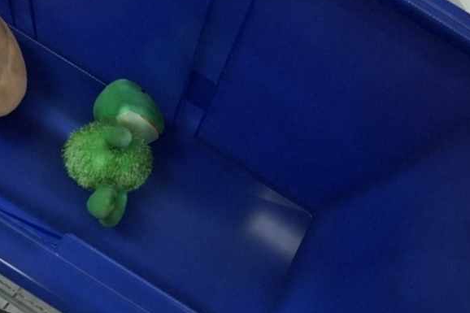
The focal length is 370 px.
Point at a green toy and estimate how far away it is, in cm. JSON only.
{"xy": [134, 116], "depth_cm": 19.2}
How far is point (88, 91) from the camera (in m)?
0.230
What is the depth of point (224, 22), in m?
0.159
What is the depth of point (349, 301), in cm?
14.8
